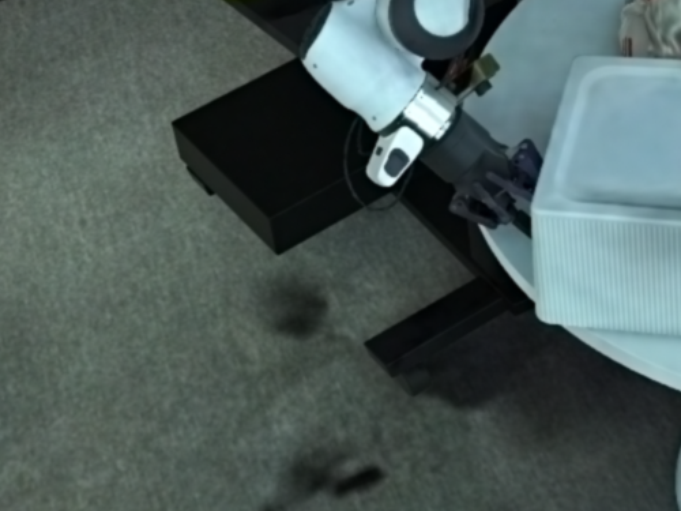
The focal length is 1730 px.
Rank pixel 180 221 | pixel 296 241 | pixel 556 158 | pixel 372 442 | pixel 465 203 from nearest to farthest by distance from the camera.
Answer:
1. pixel 556 158
2. pixel 465 203
3. pixel 372 442
4. pixel 296 241
5. pixel 180 221

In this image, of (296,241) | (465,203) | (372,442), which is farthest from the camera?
(296,241)

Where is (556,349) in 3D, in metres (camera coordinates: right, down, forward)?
(0.360, 0.157, 2.889)

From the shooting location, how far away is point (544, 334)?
2.918m

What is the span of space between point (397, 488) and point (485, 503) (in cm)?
14.4

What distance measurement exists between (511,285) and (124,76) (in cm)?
114.4

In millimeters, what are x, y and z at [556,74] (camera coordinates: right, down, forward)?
(281, -235, 2236)

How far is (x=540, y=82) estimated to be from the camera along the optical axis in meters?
2.229

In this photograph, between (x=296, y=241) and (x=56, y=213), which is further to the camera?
(x=56, y=213)

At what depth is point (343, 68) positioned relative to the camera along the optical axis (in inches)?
73.71

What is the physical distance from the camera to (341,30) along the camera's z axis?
1.868 meters

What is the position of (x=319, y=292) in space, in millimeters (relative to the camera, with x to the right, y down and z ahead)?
(-37, 64, 3076)

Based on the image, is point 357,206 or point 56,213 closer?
point 357,206

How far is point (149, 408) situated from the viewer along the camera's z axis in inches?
115.76

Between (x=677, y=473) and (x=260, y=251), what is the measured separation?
0.909 meters

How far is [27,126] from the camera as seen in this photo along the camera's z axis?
3.558 meters

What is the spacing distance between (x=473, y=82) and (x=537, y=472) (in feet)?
3.093

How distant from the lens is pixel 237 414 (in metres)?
2.898

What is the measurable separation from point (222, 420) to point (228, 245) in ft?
1.383

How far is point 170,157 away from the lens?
341.4 cm

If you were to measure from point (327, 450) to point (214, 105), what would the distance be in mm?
725

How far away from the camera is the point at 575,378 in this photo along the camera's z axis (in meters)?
2.837

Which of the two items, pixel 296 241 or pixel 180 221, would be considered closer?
pixel 296 241
